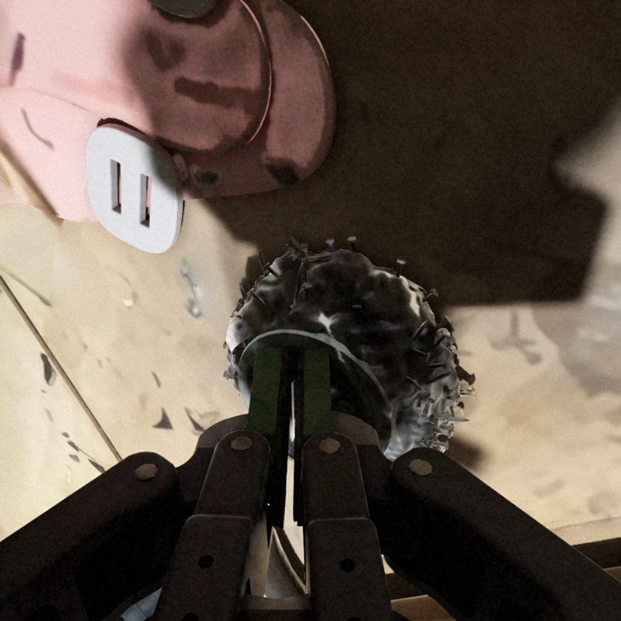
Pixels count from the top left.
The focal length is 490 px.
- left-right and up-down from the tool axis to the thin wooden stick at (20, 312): 151 mm to the left and 35 mm down.
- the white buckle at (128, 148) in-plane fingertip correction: 58 mm to the left and 59 mm up.
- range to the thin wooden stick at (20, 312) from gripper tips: 191 mm.
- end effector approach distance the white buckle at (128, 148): 55 mm.
